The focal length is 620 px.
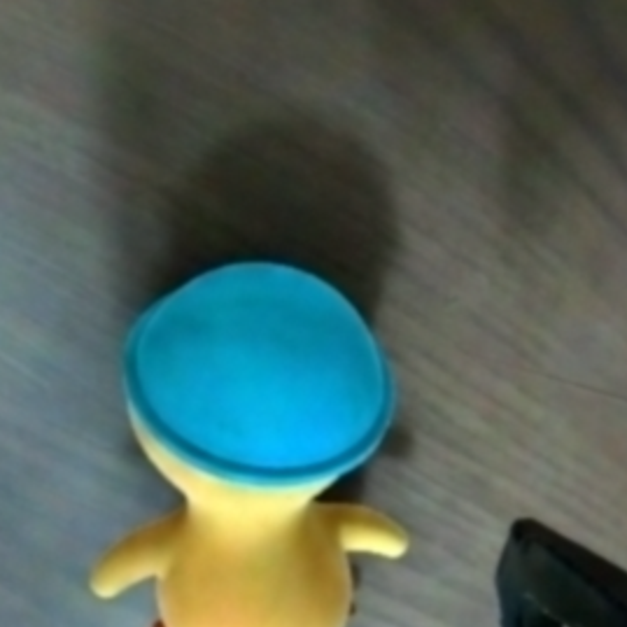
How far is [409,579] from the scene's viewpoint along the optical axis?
183mm

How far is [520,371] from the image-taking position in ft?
0.543

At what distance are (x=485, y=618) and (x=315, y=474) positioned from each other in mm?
136

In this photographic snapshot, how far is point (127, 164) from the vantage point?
0.132m

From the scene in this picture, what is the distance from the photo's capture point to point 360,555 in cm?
17.6

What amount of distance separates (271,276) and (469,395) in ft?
0.249

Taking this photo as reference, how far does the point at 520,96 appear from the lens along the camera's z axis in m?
0.142

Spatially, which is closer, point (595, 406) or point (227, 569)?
point (227, 569)

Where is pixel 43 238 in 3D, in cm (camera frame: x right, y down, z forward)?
(-6.1, -1.8, 13.3)

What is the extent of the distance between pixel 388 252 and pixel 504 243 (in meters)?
0.031

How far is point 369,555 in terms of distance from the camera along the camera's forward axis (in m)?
0.177

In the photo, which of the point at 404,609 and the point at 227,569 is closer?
the point at 227,569

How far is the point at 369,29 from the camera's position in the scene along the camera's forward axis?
132 mm

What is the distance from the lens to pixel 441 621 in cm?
19.2

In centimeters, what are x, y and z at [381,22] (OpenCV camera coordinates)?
(1.6, -6.6, 13.2)

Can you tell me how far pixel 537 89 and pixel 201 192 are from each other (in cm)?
8.5

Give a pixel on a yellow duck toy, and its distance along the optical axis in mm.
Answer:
(264, 611), 120 mm
